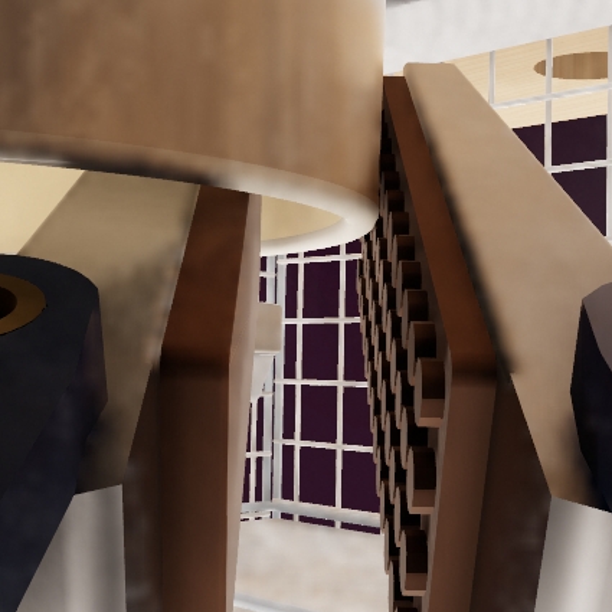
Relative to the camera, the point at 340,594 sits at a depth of 34.2cm.
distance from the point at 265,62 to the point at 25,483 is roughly 3.7cm
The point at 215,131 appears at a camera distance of 6.1cm.
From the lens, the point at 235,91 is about 6.2cm away.
